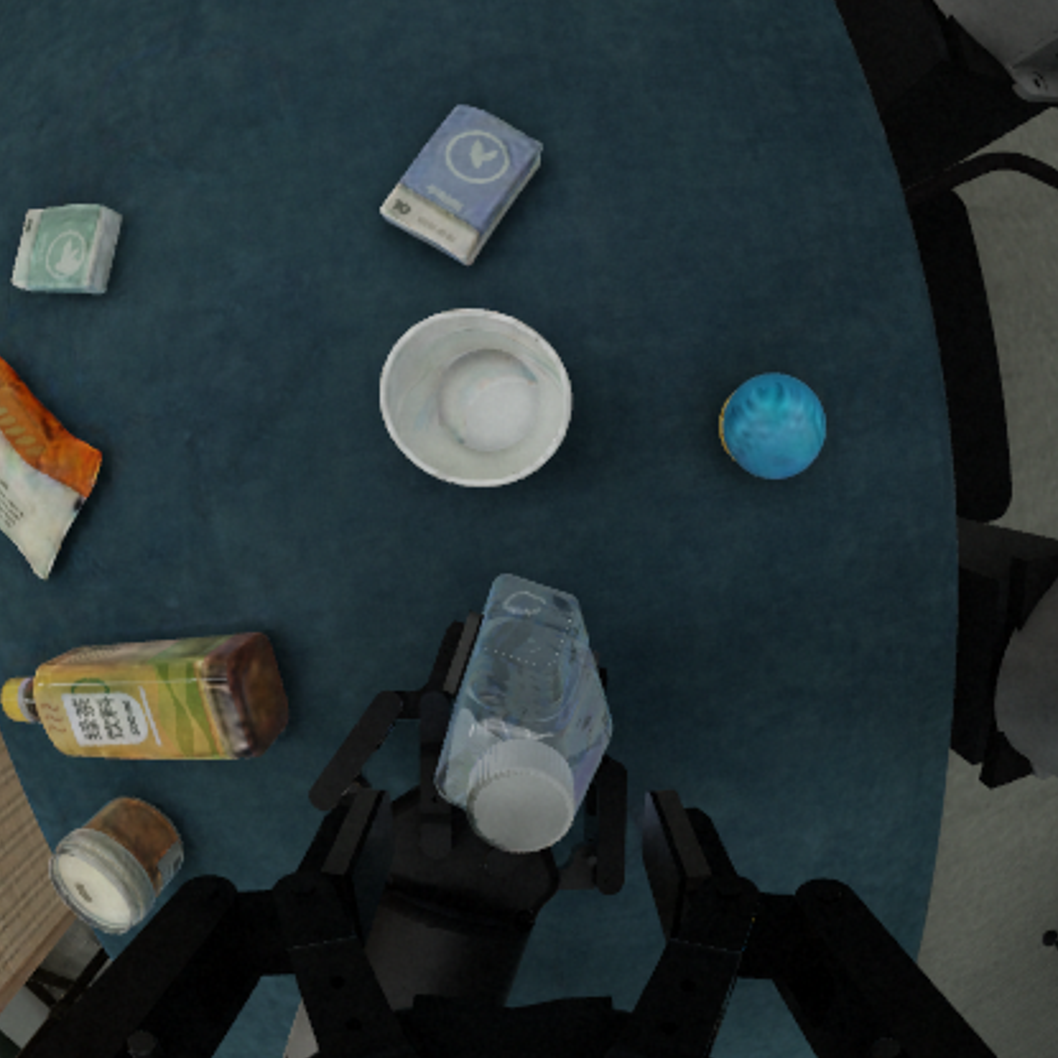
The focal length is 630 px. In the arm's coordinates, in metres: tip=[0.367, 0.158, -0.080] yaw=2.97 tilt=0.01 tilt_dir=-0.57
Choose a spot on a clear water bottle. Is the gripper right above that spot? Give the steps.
Clear water bottle: at (521, 651)
Spot straight below the gripper: (518, 804)
Offset right in the picture ≈ 0.000 m
Offset up in the picture ≈ 0.021 m
Picture right, in the arm's axes = (cos(yaw), sin(yaw)) = (cos(2.97), sin(2.97)) = (-0.985, 0.171)
Picture up, in the arm's axes = (-sin(yaw), cos(yaw)) = (-0.171, -0.985)
Move = offset right × picture right + offset up × picture up = 0.000 × (-0.985, 0.171) + 0.021 × (-0.171, -0.985) = (-0.004, -0.021) m
Target = tip + move = (0.367, 0.158) + (-0.004, -0.021) = (0.363, 0.137) m
Distance to move = √((-0.004)² + (-0.021)²) = 0.021 m
Lined up (within 0.02 m)? 0.021 ≥ 0.02, so no
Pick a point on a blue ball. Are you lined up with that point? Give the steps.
Blue ball: at (791, 429)
Spot straight below the gripper: (518, 804)
Offset right in the picture ≈ 0.120 m
Offset up in the picture ≈ 0.098 m
Picture right, in the arm's axes = (cos(yaw), sin(yaw)) = (cos(2.97), sin(2.97)) = (-0.985, 0.171)
Picture up, in the arm's axes = (-sin(yaw), cos(yaw)) = (-0.171, -0.985)
Move = offset right × picture right + offset up × picture up = 0.120 × (-0.985, 0.171) + 0.098 × (-0.171, -0.985) = (-0.135, -0.076) m
Target = tip + move = (0.367, 0.158) + (-0.135, -0.076) = (0.232, 0.082) m
Distance to move = √((-0.135)² + (-0.076)²) = 0.155 m
Lined up (within 0.02 m)? 0.155 ≥ 0.02, so no
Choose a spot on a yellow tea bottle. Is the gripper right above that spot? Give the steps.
Yellow tea bottle: at (223, 704)
Spot straight below the gripper: (518, 804)
Offset right in the picture ≈ -0.149 m
Offset up in the picture ≈ -0.038 m (as if seen from straight overhead; perspective puts the point's pixel above the landing spot)
Picture right, in the arm's axes = (cos(yaw), sin(yaw)) = (cos(2.97), sin(2.97)) = (-0.985, 0.171)
Picture up, in the arm's axes = (-sin(yaw), cos(yaw)) = (-0.171, -0.985)
Move = offset right × picture right + offset up × picture up = -0.149 × (-0.985, 0.171) + (-0.038) × (-0.171, -0.985) = (0.153, 0.012) m
Target = tip + move = (0.367, 0.158) + (0.153, 0.012) = (0.520, 0.170) m
Distance to move = √(0.153² + 0.012²) = 0.153 m
Lined up (within 0.02 m)? 0.153 ≥ 0.02, so no
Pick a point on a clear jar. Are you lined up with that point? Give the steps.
Clear jar: at (138, 827)
Spot straight below the gripper: (518, 804)
Offset right in the picture ≈ -0.248 m
Offset up in the picture ≈ -0.157 m
Picture right, in the arm's axes = (cos(yaw), sin(yaw)) = (cos(2.97), sin(2.97)) = (-0.985, 0.171)
Picture up, in the arm's axes = (-sin(yaw), cos(yaw)) = (-0.171, -0.985)
Move = offset right × picture right + offset up × picture up = -0.248 × (-0.985, 0.171) + (-0.157) × (-0.171, -0.985) = (0.271, 0.112) m
Target = tip + move = (0.367, 0.158) + (0.271, 0.112) = (0.638, 0.270) m
Distance to move = √(0.271² + 0.112²) = 0.293 m
Lined up (within 0.02 m)? 0.293 ≥ 0.02, so no
